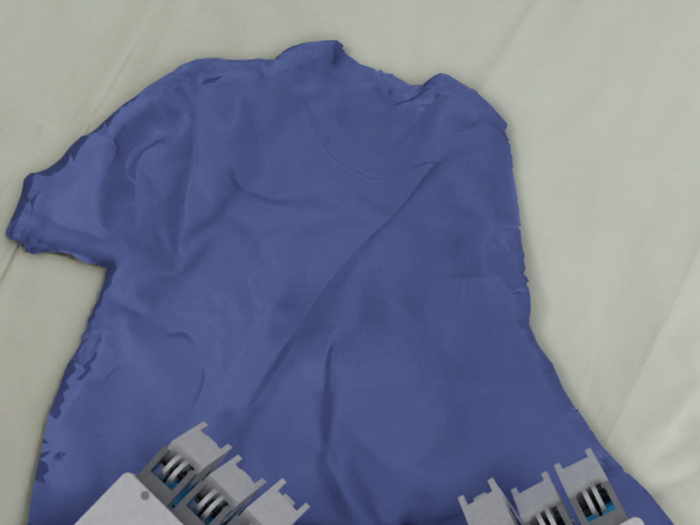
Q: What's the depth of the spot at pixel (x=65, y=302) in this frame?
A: 116.8 cm
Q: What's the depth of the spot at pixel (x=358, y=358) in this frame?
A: 112.8 cm
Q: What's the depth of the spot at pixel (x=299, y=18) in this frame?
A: 129.7 cm
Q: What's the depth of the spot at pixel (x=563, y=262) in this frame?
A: 118.7 cm
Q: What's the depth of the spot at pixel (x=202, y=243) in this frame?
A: 118.2 cm
